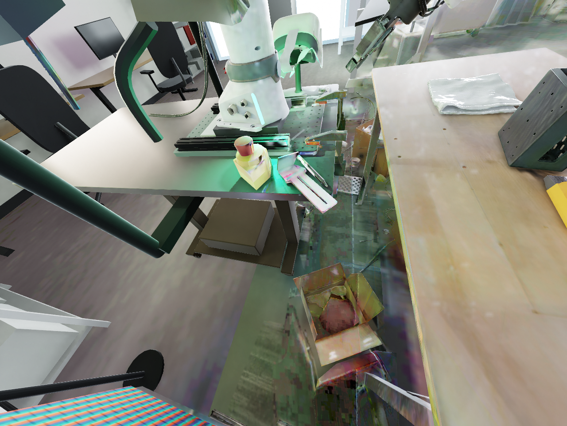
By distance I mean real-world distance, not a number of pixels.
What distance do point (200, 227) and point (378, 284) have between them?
1.26 m

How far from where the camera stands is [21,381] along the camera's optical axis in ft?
2.95

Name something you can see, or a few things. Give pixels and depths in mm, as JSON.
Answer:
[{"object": "yellow container", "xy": [258, 165], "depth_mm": 400}, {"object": "bracket", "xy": [286, 162], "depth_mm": 443}, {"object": "white folded cloth", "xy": [495, 89], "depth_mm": 543}]

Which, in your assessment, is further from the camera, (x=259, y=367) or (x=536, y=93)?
(x=259, y=367)

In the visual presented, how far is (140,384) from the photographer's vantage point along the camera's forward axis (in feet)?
3.18

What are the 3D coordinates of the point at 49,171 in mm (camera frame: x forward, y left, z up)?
(250, 324, 57)

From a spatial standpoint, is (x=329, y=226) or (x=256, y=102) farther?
(x=329, y=226)

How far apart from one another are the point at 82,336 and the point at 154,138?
1.47 m

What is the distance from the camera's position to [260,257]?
1159 mm

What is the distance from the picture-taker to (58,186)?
0.26 meters

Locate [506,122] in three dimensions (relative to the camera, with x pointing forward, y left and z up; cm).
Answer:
(43.3, -53.5, 21.6)

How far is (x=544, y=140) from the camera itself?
1.100 ft

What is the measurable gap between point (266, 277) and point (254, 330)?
0.993ft

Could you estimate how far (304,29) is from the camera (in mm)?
565

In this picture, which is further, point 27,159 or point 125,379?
point 125,379

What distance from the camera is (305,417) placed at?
808 mm

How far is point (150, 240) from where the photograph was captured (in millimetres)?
392

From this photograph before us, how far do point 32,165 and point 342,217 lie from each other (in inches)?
54.96
